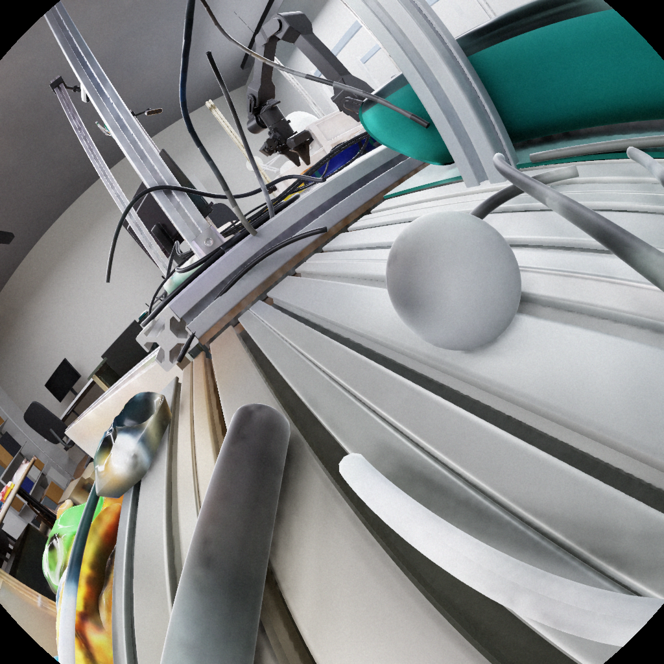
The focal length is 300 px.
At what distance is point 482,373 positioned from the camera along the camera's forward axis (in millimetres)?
58

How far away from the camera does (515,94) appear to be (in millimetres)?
107

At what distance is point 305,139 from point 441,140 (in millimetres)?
617

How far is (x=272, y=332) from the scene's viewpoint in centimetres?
15.0

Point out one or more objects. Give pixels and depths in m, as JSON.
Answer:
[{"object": "dark bar", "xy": [227, 534], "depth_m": 0.042}, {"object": "light grey disc", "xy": [443, 272], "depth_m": 0.051}]

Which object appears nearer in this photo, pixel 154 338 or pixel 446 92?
pixel 446 92

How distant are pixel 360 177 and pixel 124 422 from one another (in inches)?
11.11

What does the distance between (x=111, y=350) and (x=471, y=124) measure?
2.197 m

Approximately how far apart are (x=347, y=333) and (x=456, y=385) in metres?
0.058

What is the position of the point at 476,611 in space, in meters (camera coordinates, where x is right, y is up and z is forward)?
(0.024, -0.046, 0.029)

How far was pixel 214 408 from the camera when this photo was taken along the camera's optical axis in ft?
0.449

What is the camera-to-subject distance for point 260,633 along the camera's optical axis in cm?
3.4

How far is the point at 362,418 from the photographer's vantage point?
69mm

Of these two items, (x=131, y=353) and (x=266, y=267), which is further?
(x=131, y=353)

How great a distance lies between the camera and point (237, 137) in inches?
49.51

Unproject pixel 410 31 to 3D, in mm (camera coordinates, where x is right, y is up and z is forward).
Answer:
(41, 157, 93)

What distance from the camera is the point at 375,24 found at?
0.328 ft
